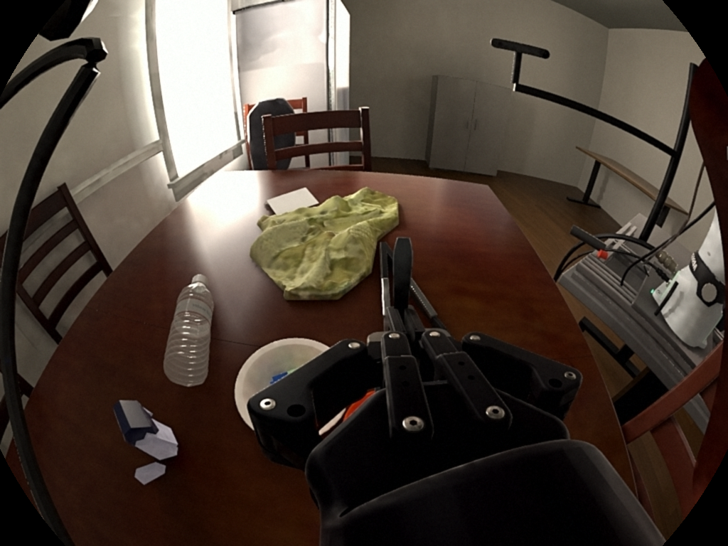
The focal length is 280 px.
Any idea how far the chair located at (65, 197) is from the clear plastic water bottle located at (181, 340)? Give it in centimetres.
roughly 93.8 centimetres
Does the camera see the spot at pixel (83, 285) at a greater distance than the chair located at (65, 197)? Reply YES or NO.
YES
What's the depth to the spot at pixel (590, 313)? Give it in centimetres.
roughly 140.8 centimetres
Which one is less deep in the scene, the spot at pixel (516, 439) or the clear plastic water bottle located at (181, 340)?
the spot at pixel (516, 439)
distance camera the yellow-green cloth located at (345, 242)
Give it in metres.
roughly 0.495 metres
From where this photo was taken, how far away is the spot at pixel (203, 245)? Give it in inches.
roughly 22.2 inches
